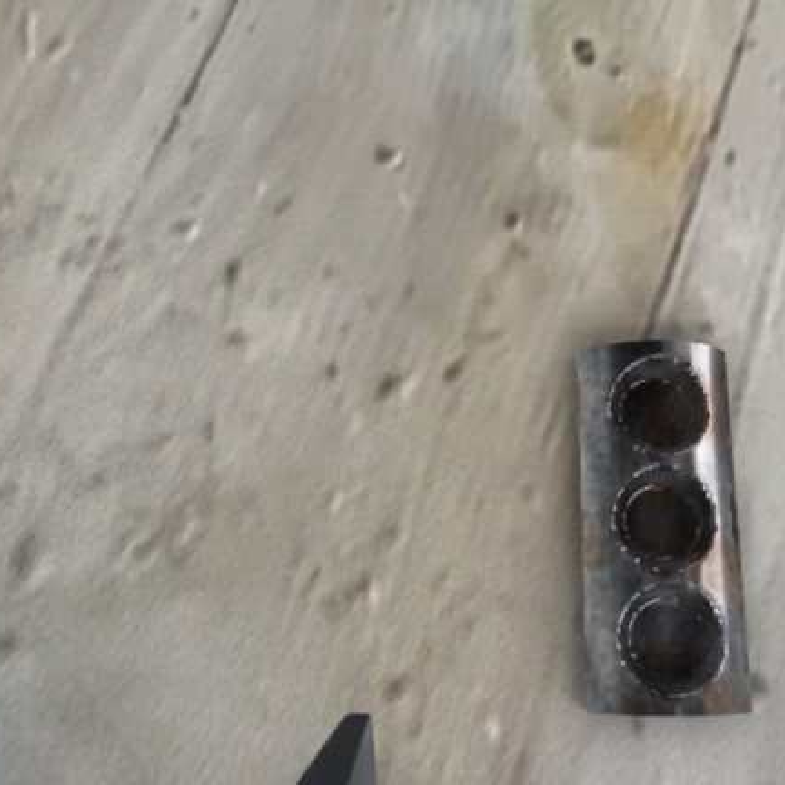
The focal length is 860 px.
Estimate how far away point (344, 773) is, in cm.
9.3
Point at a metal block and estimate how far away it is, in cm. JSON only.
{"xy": [645, 426], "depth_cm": 18.3}
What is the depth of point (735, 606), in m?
0.171
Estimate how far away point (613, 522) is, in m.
0.173
